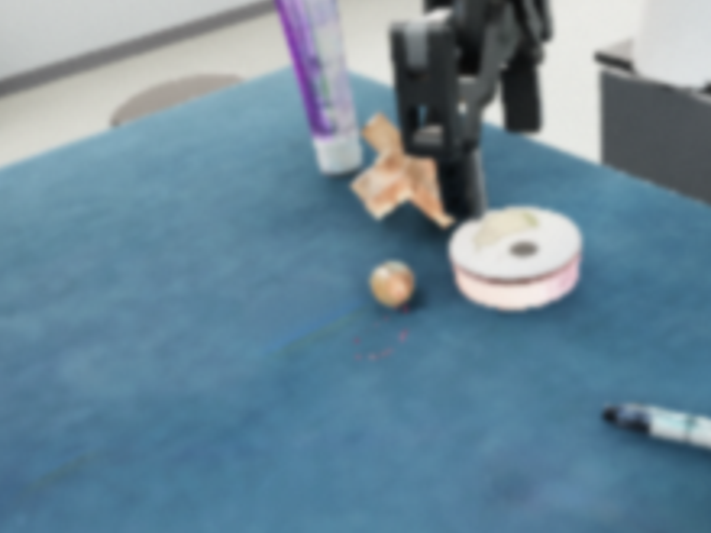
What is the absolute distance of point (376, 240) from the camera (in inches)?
18.91

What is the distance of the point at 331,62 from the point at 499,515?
33.0cm

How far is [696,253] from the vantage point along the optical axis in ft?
1.335

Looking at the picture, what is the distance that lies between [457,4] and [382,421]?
0.186 meters

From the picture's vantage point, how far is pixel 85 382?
0.416 m

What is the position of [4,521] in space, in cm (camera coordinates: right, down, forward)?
(-14.9, 10.9, 34.6)

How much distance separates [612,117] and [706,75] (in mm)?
107

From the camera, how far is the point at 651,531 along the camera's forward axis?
0.910 ft

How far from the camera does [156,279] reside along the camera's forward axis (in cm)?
49.1

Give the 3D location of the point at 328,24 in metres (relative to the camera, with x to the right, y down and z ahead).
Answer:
(-0.016, -0.165, 0.507)

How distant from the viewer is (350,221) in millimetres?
507

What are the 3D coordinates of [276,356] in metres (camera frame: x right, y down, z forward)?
(-0.039, 0.046, 0.403)

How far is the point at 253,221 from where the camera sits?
0.532 metres

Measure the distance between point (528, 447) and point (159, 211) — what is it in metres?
0.351

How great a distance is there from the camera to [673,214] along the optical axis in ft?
1.450

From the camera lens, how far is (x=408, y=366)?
0.377 m
